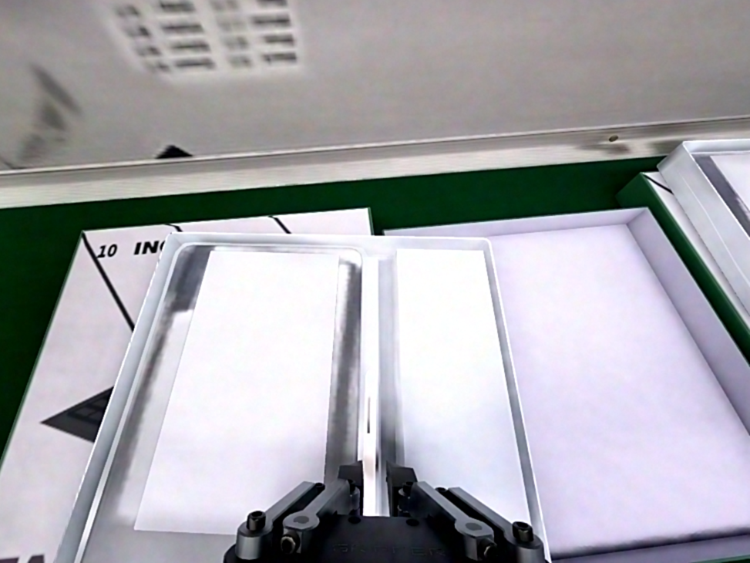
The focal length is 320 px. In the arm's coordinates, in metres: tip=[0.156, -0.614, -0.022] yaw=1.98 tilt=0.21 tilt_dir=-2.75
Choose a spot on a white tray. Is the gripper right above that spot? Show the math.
White tray: pixel (725, 222)
Spot straight below the gripper: (372, 465)
Error right in the picture: about 0.294 m
Error up in the picture: about 0.185 m
Picture right, in the arm's axes = (cos(yaw), sin(yaw)) = (cos(1.98), sin(1.98)) = (-0.398, 0.917)
Picture up, in the arm's axes = (-sin(yaw), cos(yaw)) = (-0.917, -0.398)
Move = error right * picture right + error up * picture up = 0.294 * (-0.398, 0.917) + 0.185 * (-0.917, -0.398) = (-0.287, 0.196) m
Goal = tip + move = (0.156, -0.614) + (-0.287, 0.196) = (-0.131, -0.418) m
Length of the move = sqrt((-0.287)^2 + 0.196^2) = 0.348 m
Lined up (within 0.02 m)? 0.348 >= 0.02, so no
